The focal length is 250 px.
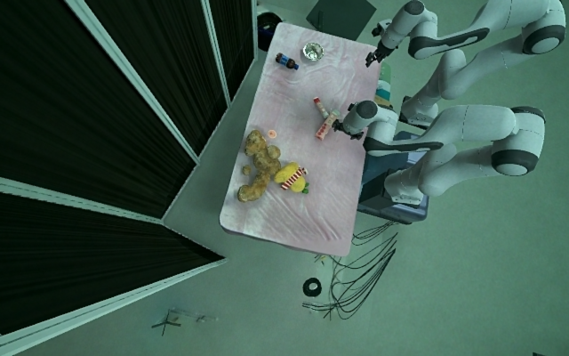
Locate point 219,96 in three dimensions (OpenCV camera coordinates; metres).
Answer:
(-0.506, -0.630, 1.926)

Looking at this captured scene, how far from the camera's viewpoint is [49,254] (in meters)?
0.504

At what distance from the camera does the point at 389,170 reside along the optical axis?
139.8 cm

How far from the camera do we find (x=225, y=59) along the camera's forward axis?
1.751 meters

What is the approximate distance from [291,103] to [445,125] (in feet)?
2.950

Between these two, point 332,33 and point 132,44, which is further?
point 332,33

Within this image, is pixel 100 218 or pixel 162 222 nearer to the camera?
pixel 100 218

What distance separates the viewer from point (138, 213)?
1.569 meters

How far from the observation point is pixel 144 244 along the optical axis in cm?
101.0

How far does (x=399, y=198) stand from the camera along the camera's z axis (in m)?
1.356

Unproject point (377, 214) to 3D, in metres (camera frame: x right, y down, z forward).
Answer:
(0.717, 0.278, 1.919)

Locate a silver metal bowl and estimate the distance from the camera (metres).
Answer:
(312, 50), 1.591 metres

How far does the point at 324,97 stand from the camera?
1515 millimetres

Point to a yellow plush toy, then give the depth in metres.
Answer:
(292, 179), 1.274 metres

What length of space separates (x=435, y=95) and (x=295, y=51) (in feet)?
2.816

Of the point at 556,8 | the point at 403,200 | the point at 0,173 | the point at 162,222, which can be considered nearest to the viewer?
the point at 0,173

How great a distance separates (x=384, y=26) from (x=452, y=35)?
0.896 ft

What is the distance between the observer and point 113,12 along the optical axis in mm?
839

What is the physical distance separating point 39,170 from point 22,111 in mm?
227

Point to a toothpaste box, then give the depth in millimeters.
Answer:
(322, 131), 1415 millimeters
